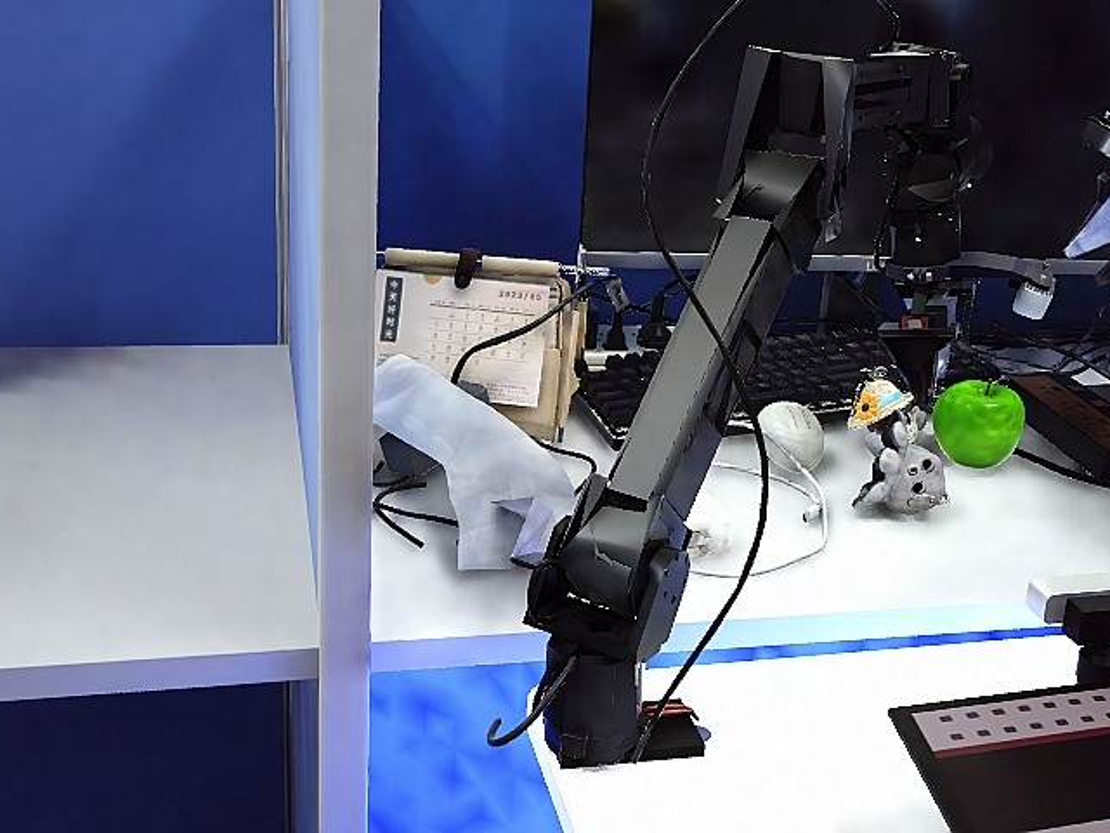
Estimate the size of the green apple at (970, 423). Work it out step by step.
Physical size ≈ 8.1 cm
Edge pixels: (933, 423), (1023, 423)
Size in pixels = 1023 - 933 = 90 px
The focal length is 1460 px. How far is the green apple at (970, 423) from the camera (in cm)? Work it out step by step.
Depth = focal length · physical size / size in pixels = 1460 · 8.1 / 90 = 131.4 cm
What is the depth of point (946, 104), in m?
1.11
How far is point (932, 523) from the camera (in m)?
1.23
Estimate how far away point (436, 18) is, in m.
1.42
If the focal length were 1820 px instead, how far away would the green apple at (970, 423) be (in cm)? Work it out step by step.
Depth = focal length · physical size / size in pixels = 1820 · 8.1 / 90 = 163.8 cm
